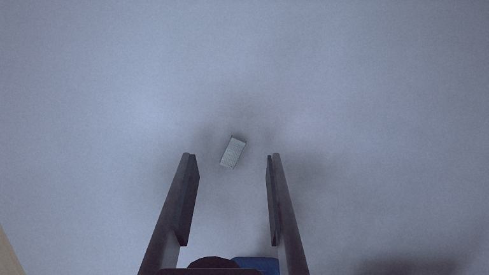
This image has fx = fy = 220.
Input: Could you work out how far sideways the hand must move to line up with the spot at pixel [165, 77]? A rough figure will do.
Output: left: 2 in
Input: Could you work out how far sideways the hand must move to line up with the spot at pixel [381, 177]? A rough figure will do.
Output: right: 5 in
Input: Looking at the gripper, is the spot at pixel [315, 192] off to its left or its right?
Output: right
Input: Teleop check — nudging the hand 0.3 in forward, would it still be short of the spot at pixel [315, 192]?
Output: yep
Input: What's the forward offset of the spot at pixel [165, 77] from the fingertips along the tool axis? A rough figure will do.
Output: roughly 2 in
Input: I need the approach-axis distance from the fingertips to the spot at pixel [381, 177]. A rough figure will do.
Output: roughly 1 in
